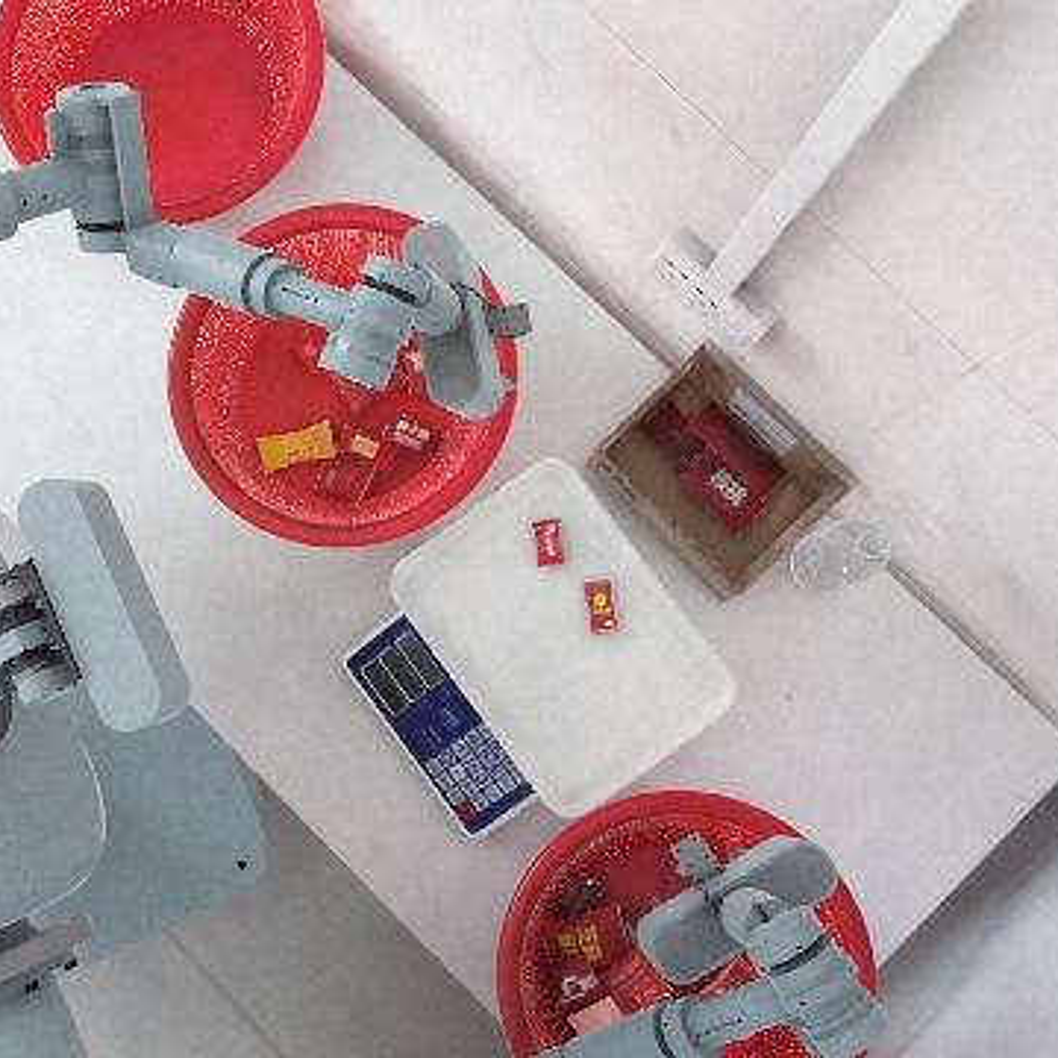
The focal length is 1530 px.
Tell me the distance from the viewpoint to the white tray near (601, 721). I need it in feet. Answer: Roughly 4.9 ft.
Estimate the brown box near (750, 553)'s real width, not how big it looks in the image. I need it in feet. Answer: Roughly 0.7 ft.
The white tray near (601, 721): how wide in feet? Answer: Roughly 1.0 ft.
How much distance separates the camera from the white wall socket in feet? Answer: Roughly 4.5 ft.
